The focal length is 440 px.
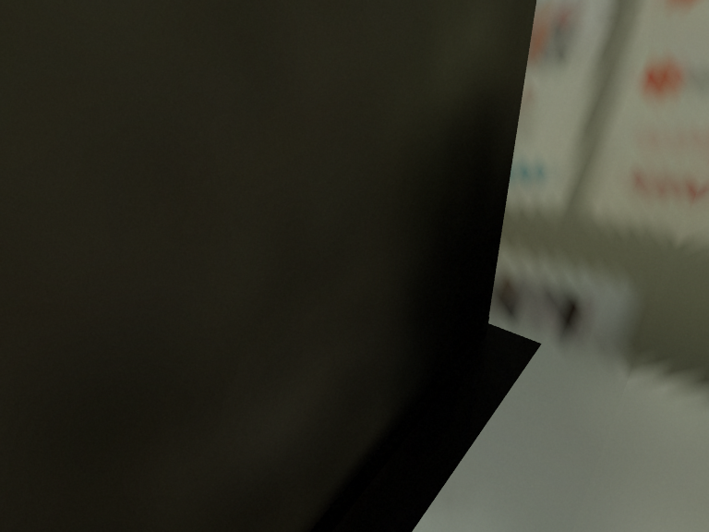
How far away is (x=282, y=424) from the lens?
0.993 metres

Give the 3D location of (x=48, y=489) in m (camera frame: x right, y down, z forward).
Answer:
(-0.414, 0.303, 0.597)

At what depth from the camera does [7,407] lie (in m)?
0.528

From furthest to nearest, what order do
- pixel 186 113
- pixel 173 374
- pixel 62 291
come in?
pixel 173 374, pixel 186 113, pixel 62 291

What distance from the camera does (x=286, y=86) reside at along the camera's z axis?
0.733m

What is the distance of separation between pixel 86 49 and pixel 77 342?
35.5cm

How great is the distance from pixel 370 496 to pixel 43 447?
113.5 centimetres

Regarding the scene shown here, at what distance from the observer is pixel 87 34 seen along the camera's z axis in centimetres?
48.7

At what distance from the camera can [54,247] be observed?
20.44 inches

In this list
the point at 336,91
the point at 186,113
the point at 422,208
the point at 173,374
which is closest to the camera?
the point at 186,113

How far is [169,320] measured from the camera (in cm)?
67.6

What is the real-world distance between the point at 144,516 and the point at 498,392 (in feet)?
4.849

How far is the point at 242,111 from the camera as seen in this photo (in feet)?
2.220

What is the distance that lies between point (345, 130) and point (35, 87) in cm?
53.6

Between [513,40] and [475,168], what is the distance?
42.6 cm

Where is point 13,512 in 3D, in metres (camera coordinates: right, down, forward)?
(-0.439, 0.317, 0.567)

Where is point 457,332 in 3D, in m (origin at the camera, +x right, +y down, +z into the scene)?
(0.423, 0.272, 1.812)

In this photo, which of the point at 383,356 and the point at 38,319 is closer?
the point at 38,319

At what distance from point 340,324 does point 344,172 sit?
371 millimetres

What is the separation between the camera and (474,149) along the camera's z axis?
4.703 feet

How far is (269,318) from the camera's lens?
2.817 feet

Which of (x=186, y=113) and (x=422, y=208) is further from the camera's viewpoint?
(x=422, y=208)
